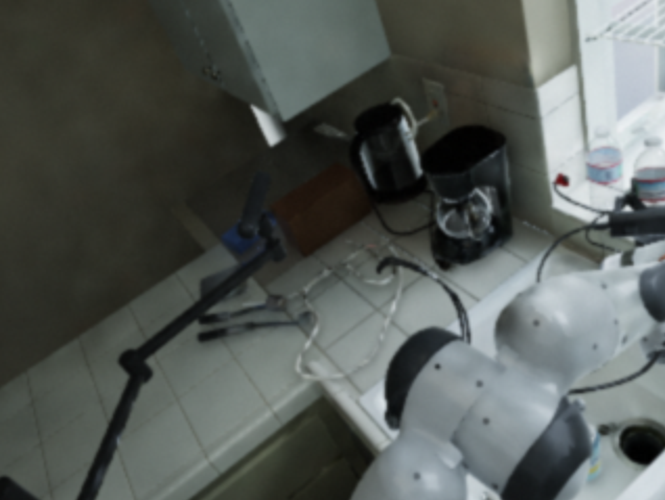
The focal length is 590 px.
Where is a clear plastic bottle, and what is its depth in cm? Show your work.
Location: (653, 187)
Endpoints: (653, 146), (653, 204)
Size in pixels = 204 - 146 = 58 px
True size ≈ 9.9 cm
Depth = focal length × true size / size in pixels = 590 × 9.9 / 58 = 100.7 cm
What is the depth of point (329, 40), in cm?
134.4
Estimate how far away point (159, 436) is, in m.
1.25
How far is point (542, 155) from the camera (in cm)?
118.1
